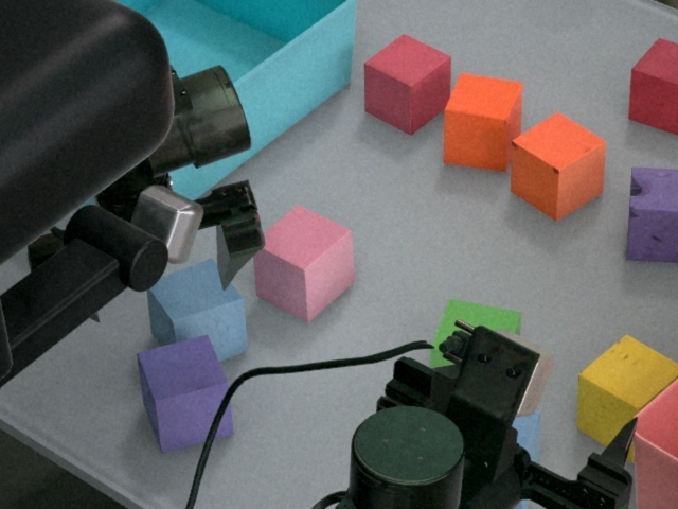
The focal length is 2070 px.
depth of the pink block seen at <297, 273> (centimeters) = 172
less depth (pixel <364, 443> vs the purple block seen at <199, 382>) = pixel <364, 443>
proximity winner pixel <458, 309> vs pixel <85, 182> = pixel <85, 182>
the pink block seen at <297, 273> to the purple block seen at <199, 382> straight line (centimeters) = 15
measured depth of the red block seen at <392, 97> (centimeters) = 192
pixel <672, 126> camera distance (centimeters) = 191
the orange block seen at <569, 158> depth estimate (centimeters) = 180
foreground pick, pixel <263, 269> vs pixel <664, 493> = pixel <664, 493>
